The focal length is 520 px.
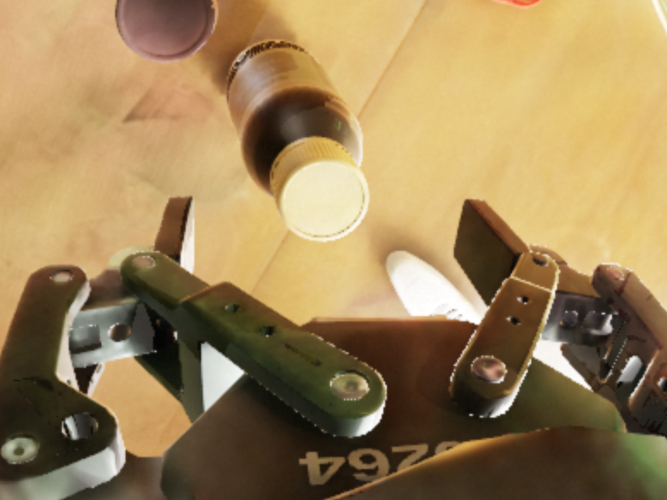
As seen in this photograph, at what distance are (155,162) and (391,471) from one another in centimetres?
34.8

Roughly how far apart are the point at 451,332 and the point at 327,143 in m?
0.10

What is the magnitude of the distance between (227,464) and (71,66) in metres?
0.35

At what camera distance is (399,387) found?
0.287ft

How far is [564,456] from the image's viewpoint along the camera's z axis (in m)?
0.04

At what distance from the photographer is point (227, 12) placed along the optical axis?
0.33m

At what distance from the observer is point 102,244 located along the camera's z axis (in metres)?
0.40

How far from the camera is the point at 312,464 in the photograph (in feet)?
0.23

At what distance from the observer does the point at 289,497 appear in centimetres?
6.6

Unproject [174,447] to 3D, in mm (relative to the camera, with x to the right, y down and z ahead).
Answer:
(-23, 29, 71)

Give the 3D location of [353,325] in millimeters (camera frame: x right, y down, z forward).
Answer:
(4, 15, 102)

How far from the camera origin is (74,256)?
0.40m

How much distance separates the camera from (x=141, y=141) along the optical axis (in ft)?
1.19

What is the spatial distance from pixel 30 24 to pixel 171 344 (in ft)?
1.02

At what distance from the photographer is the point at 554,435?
0.05 meters

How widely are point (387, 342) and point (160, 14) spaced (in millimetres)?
198

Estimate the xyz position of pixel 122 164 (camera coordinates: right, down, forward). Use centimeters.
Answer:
(-15.8, -6.6, 36.8)
